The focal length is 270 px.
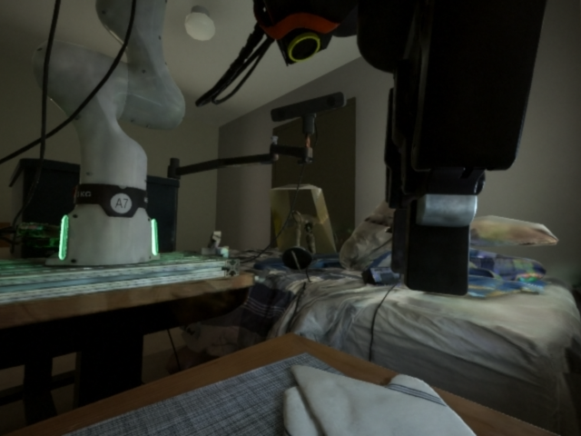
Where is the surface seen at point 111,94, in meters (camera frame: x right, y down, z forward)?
(-0.320, -0.218, 0.462)

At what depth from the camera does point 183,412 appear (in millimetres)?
287

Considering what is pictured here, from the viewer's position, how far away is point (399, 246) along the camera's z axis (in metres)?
0.158

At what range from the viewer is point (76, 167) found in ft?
2.153

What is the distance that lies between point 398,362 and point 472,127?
0.691m

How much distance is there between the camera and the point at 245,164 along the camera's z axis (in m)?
0.744

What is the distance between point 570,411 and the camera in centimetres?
47.9

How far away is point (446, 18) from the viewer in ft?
0.258

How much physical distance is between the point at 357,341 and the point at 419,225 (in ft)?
2.250

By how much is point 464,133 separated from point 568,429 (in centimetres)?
69.0

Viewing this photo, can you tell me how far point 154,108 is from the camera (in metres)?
0.520

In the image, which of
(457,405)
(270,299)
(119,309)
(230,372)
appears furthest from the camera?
(270,299)

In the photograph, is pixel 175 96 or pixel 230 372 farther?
pixel 175 96

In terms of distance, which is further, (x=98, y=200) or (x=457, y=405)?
(x=98, y=200)

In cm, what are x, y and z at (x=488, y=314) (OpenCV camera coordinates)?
(47.5, 23.4, 67.0)

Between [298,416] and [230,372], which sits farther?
[230,372]

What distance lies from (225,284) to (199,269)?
0.235 ft

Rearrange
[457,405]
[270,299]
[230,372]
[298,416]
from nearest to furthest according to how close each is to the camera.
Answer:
[298,416], [457,405], [230,372], [270,299]

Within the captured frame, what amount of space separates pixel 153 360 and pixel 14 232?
1.513m

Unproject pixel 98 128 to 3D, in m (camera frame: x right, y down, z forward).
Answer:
(-0.336, -0.155, 0.450)

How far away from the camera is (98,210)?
44.8 cm

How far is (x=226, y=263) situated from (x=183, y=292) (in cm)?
11.1

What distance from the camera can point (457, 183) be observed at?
0.321 ft
